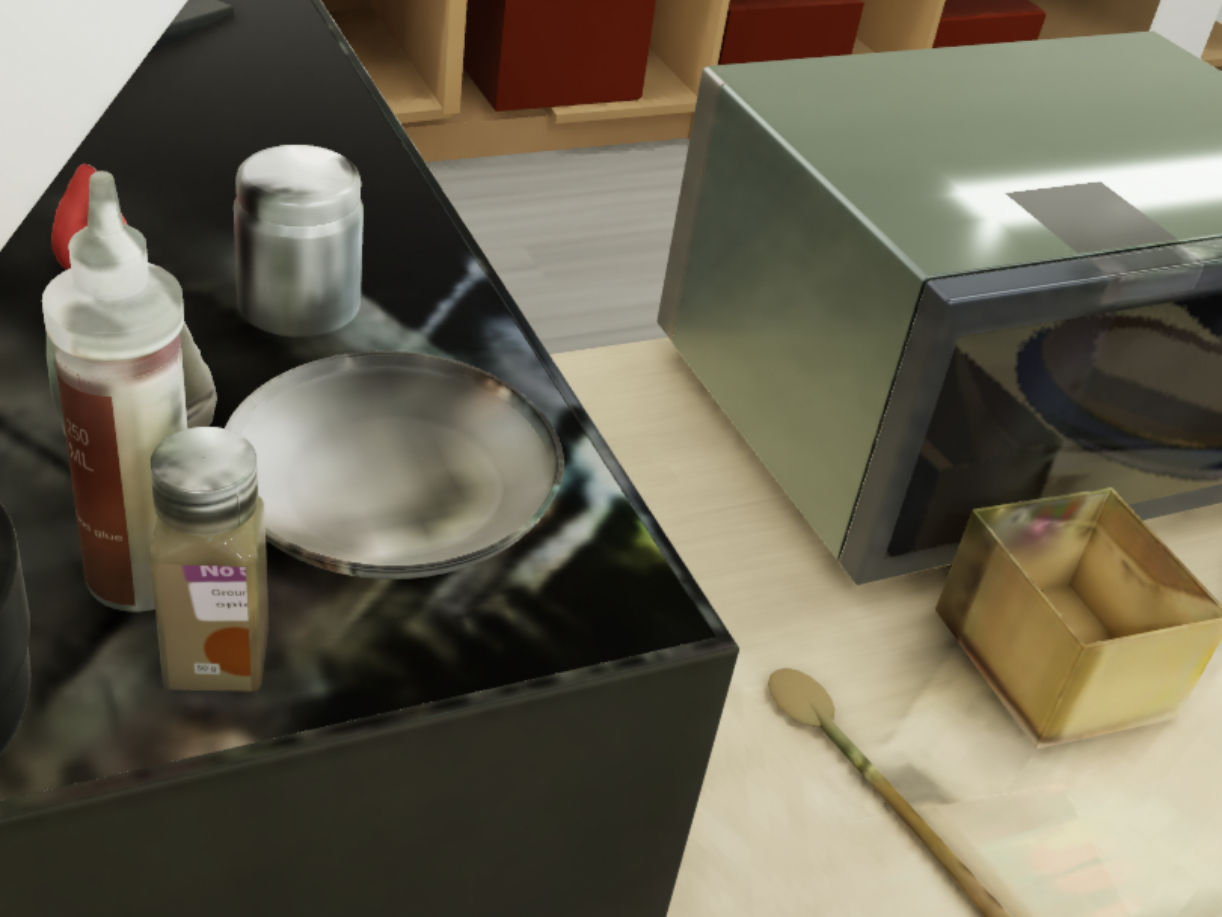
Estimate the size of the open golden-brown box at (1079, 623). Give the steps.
True size ≈ 21.6 cm
Edges: (972, 509), (1169, 719)
Size in the image = √((1169 − 972)² + (719 − 509)²) = 288 px
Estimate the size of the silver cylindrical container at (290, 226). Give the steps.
True size ≈ 9.2 cm
Edges: (298, 144), (298, 337)
Size in the image = 337 − 144 = 193 px
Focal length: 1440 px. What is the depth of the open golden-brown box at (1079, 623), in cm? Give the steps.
Distance = focal length × true size ÷ size in the image = 1440 × 21.6 ÷ 288 = 108.0 cm
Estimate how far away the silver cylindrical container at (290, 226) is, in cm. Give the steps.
Distance = focal length × true size ÷ size in the image = 1440 × 9.2 ÷ 193 = 68.6 cm
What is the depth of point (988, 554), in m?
1.098
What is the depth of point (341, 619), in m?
0.551
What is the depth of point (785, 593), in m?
1.178
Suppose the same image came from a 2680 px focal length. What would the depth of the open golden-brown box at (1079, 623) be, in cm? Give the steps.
Distance = focal length × true size ÷ size in the image = 2680 × 21.6 ÷ 288 = 201.0 cm
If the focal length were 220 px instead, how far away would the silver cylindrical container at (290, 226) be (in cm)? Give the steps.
Distance = focal length × true size ÷ size in the image = 220 × 9.2 ÷ 193 = 10.5 cm
